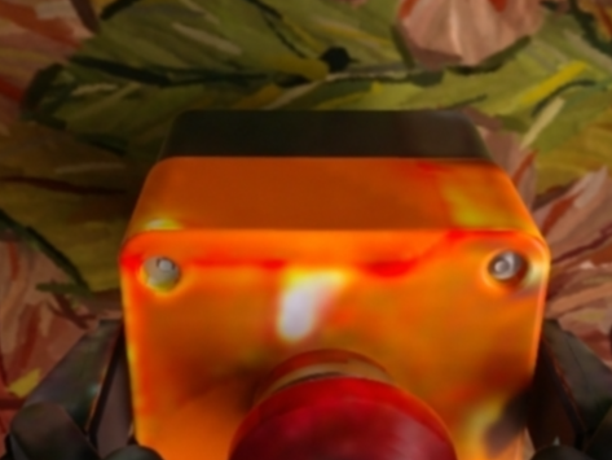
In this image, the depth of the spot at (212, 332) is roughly 15.8 centimetres.
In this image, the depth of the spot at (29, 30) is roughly 22.7 centimetres.
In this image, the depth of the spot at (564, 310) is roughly 26.9 centimetres.
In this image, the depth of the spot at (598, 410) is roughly 15.1 centimetres.
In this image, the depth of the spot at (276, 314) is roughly 15.7 centimetres.
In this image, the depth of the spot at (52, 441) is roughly 13.5 centimetres.
